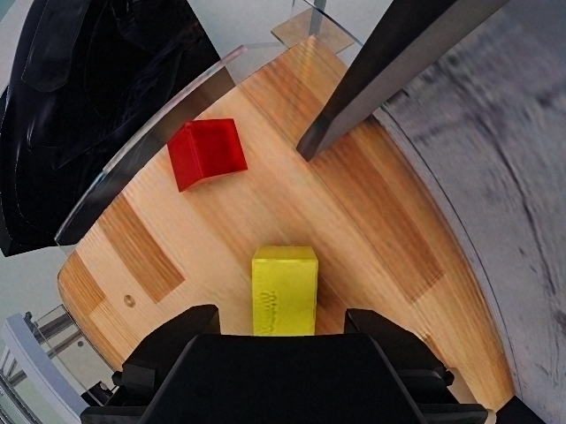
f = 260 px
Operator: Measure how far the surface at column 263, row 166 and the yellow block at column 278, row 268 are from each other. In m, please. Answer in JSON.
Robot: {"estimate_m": 0.054}
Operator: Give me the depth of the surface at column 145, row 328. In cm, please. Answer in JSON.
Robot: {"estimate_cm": 13.6}
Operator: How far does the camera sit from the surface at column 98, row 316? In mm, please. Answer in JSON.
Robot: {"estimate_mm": 136}
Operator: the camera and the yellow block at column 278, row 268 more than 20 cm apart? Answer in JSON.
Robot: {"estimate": false}
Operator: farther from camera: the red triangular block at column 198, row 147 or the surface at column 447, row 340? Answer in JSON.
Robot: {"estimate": "surface at column 447, row 340"}
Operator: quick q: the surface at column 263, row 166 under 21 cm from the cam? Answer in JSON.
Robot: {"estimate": true}
